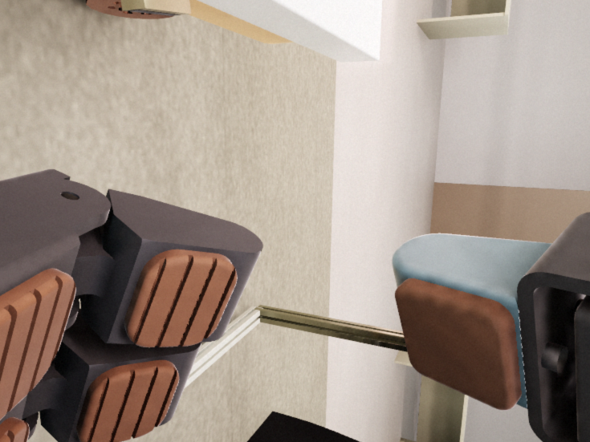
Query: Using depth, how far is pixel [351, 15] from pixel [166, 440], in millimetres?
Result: 1141 mm.
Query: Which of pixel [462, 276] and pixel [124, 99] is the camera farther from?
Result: Pixel [124, 99].
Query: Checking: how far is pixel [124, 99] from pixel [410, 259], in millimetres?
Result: 898 mm.
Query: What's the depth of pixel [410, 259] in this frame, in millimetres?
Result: 73 mm.
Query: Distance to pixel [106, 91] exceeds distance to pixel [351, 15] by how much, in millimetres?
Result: 665 mm.
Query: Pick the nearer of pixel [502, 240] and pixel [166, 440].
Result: Pixel [502, 240].
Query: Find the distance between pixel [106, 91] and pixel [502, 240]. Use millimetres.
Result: 879 mm.
